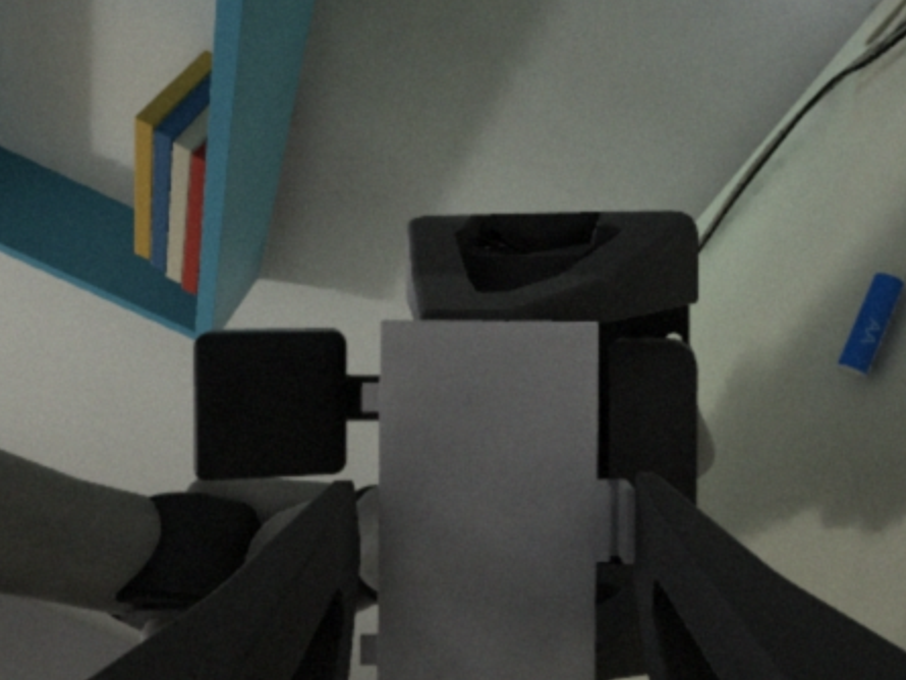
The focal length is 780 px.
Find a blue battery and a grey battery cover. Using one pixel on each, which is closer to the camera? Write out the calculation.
Blue battery: at (872, 314), depth ≈ 37.1 cm
Grey battery cover: at (532, 540), depth ≈ 11.0 cm
Compare the depths: 11.0 < 37.1
Closer to the camera: grey battery cover
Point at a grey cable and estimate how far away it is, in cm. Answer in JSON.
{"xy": [882, 37], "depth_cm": 51.7}
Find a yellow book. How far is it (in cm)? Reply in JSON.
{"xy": [141, 200], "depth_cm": 75.7}
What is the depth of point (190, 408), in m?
1.328
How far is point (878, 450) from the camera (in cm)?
34.0
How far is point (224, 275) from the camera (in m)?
0.838
